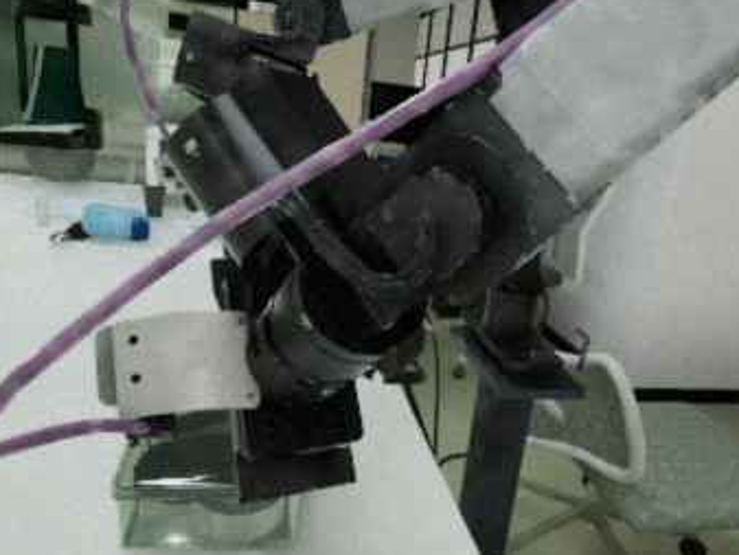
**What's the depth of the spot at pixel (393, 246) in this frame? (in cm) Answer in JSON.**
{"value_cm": 21.1}

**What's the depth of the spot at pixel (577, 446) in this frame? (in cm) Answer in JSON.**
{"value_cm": 116.1}

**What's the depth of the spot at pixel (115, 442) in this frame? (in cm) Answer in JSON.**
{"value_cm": 53.6}

